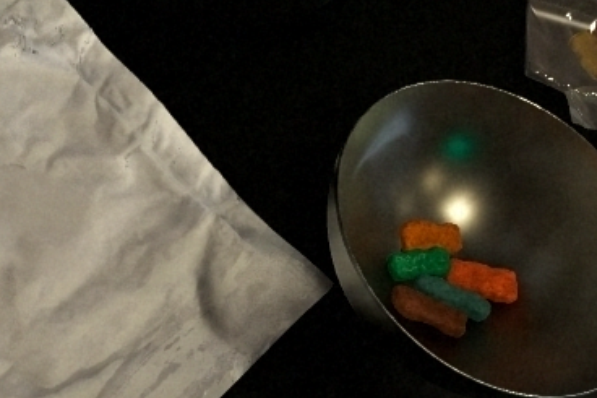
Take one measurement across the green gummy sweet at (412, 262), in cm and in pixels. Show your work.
Actual size ≈ 2.7 cm
Endpoints: (387, 265), (449, 260)
Size in pixels = sqrt((449 - 387)^2 + (265 - 260)^2) = 62 px
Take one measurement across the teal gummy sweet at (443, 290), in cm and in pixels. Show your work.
Actual size ≈ 3.0 cm
Endpoints: (417, 277), (488, 313)
Size in pixels = sqrt((488 - 417)^2 + (313 - 277)^2) = 80 px
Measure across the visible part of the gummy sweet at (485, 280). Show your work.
Actual size ≈ 2.7 cm
Endpoints: (451, 269), (517, 291)
Size in pixels = sqrt((517 - 451)^2 + (291 - 269)^2) = 70 px
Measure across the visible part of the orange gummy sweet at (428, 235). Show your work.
Actual size ≈ 2.7 cm
Endpoints: (399, 233), (460, 239)
Size in pixels = sqrt((460 - 399)^2 + (239 - 233)^2) = 61 px
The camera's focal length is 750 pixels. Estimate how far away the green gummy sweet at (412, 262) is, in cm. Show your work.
Depth = focal length * actual size / size in pixels = 750 * 2.7 / 62 = 32.7 cm
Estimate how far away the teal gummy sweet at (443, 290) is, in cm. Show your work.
Depth = focal length * actual size / size in pixels = 750 * 3.0 / 80 = 28.1 cm
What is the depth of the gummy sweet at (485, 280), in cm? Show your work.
Depth = focal length * actual size / size in pixels = 750 * 2.7 / 70 = 28.9 cm
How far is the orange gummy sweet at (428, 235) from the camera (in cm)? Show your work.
Depth = focal length * actual size / size in pixels = 750 * 2.7 / 61 = 33.2 cm
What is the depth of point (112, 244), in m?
0.288
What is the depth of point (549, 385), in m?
0.263
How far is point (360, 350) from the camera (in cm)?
28.9
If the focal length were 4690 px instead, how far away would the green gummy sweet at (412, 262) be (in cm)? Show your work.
Depth = focal length * actual size / size in pixels = 4690 * 2.7 / 62 = 204.2 cm
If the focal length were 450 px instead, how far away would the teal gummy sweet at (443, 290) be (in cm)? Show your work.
Depth = focal length * actual size / size in pixels = 450 * 3.0 / 80 = 16.9 cm
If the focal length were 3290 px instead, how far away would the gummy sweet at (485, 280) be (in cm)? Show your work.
Depth = focal length * actual size / size in pixels = 3290 * 2.7 / 70 = 126.9 cm
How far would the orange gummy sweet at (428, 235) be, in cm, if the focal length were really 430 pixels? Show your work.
Depth = focal length * actual size / size in pixels = 430 * 2.7 / 61 = 19.0 cm
